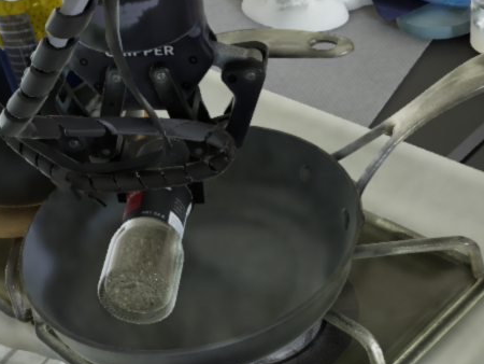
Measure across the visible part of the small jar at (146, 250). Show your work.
Real span ≈ 4.3 cm
Edge pixels: (109, 243), (183, 258)
Span in the image = √((183 - 109)² + (258 - 243)²) = 76 px
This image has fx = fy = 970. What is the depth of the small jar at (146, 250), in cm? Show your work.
Distance = focal length · real span / span in the image = 970 · 4.3 / 76 = 54.9 cm
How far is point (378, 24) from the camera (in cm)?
117.1
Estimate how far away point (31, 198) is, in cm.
67.3
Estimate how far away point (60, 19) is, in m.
0.317
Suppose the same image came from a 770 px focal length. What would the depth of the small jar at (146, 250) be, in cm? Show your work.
Distance = focal length · real span / span in the image = 770 · 4.3 / 76 = 43.6 cm
